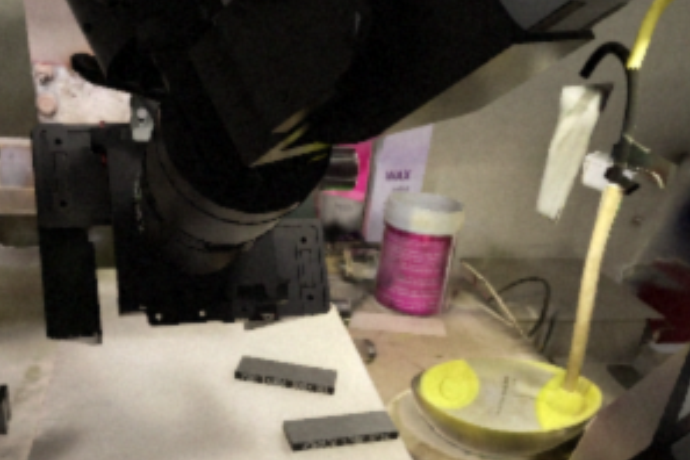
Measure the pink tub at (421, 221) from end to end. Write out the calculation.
Real span ≈ 16.5 cm
Edge pixels: (410, 315), (427, 193)
Apparent span = sqrt((427 - 410)^2 + (315 - 193)^2) = 123 px
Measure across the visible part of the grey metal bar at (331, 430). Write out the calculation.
Real span ≈ 7.2 cm
Edge pixels: (286, 436), (394, 423)
Apparent span = sqrt((394 - 286)^2 + (436 - 423)^2) = 109 px
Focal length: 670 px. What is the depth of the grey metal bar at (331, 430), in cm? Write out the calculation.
Distance = focal length * real span / apparent span = 670 * 7.2 / 109 = 44.3 cm
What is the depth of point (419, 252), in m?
0.803
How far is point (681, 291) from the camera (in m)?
1.154
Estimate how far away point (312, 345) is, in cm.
52.0
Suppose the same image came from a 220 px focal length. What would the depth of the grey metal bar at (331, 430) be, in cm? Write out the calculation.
Distance = focal length * real span / apparent span = 220 * 7.2 / 109 = 14.5 cm
